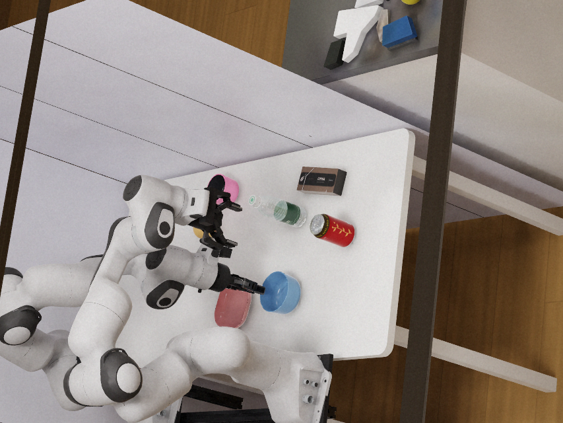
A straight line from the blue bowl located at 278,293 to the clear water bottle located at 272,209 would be 0.8 ft long.
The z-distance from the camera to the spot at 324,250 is 14.6 ft.
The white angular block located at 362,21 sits 13.5 ft from the camera.
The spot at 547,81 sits 13.6 ft from the camera.
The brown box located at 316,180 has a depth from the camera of 14.8 ft.
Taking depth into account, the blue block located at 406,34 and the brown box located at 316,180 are 2.2 ft apart.
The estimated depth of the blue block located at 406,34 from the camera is 13.0 ft.
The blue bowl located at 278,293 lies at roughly 14.9 ft from the camera.
